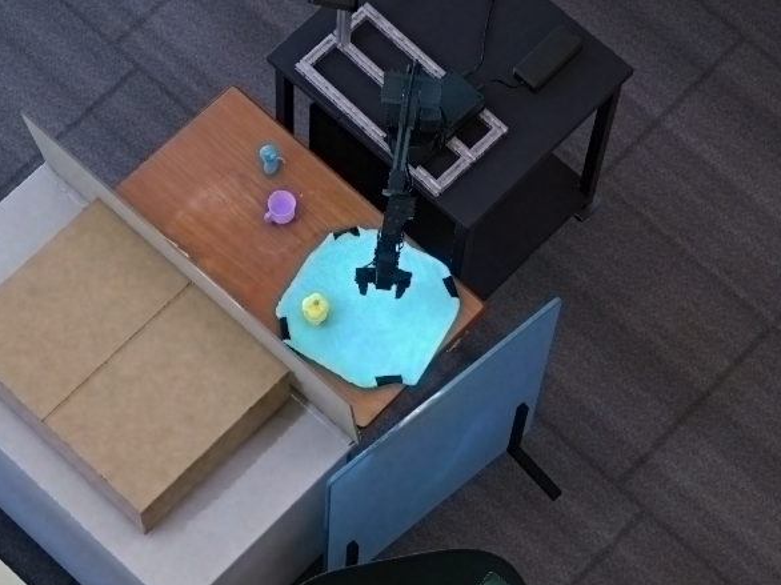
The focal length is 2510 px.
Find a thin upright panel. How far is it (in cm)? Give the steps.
Location: (308, 380)
Edges: (30, 132), (356, 425)
Size in the image = √((356 - 30)² + (425 - 132)²) = 438 px
True size ≈ 83.4 cm
Depth = focal length · true size / size in the image = 2510 · 83.4 / 438 = 477.9 cm
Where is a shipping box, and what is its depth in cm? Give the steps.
Location: (171, 357)
Edges: (20, 267), (225, 459)
Size in the image = √((225 - 20)² + (459 - 267)²) = 281 px
True size ≈ 51.8 cm
Depth = focal length · true size / size in the image = 2510 · 51.8 / 281 = 462.7 cm
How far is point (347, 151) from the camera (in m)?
5.036
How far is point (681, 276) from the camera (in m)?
5.413
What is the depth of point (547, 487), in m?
5.209
